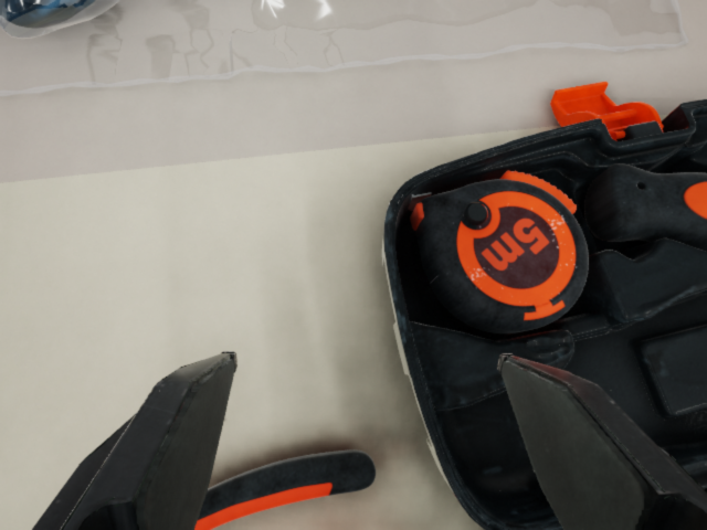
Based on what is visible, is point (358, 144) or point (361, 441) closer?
point (361, 441)

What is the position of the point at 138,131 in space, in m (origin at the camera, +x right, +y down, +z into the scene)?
(-0.104, -0.065, 0.192)

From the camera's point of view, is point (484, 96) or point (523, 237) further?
point (484, 96)

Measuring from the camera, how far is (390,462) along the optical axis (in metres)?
0.158

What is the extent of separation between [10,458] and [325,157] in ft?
0.586

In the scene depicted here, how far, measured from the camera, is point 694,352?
157mm

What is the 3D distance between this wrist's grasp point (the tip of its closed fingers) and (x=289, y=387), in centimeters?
6.8

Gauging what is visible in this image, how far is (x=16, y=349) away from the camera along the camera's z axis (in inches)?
6.43

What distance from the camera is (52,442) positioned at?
0.508ft

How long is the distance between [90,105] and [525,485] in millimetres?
257

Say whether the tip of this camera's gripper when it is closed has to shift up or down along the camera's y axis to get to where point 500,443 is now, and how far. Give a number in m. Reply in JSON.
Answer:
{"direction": "down", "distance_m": 0.045}

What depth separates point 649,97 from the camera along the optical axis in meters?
0.209

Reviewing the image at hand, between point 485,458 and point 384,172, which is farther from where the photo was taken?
point 384,172

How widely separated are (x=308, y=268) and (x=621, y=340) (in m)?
0.135

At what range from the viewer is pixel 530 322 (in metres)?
0.144

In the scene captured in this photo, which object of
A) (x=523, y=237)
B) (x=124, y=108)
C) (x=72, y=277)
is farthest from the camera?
(x=124, y=108)

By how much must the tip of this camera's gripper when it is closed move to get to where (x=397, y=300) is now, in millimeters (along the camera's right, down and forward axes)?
(12, -13, 34)

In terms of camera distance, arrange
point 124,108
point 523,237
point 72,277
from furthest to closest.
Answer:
1. point 124,108
2. point 72,277
3. point 523,237

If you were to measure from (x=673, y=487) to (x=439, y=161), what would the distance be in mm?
160

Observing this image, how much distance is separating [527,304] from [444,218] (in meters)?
0.044

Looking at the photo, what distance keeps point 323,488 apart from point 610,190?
16.1cm

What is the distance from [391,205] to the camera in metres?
0.152

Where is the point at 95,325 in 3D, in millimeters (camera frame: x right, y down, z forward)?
(-109, 25, 167)

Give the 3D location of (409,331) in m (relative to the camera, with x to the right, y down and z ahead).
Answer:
(0.020, 0.024, 0.140)

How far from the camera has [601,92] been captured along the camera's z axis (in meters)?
0.203

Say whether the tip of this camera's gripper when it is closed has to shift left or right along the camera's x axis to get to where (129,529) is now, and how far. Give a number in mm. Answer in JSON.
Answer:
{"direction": "left", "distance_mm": 34}

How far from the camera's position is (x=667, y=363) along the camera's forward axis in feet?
0.511
